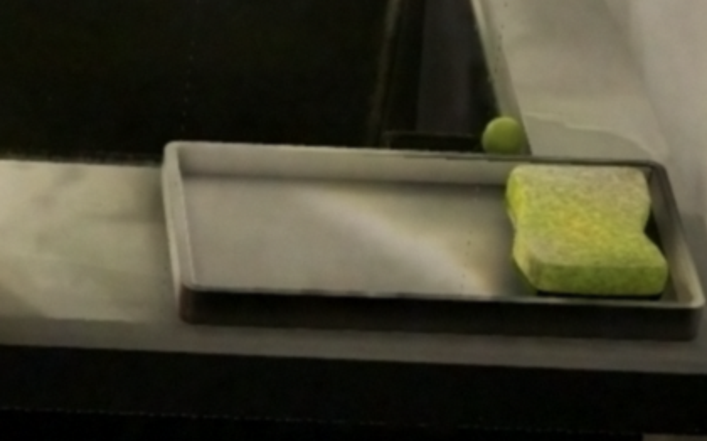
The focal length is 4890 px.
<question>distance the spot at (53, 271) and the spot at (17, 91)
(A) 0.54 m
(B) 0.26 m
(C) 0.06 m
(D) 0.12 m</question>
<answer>(A)</answer>
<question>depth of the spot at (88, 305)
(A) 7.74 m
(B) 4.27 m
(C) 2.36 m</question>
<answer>(C)</answer>
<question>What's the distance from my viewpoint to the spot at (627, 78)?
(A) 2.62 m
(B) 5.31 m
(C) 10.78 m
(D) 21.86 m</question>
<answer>(A)</answer>
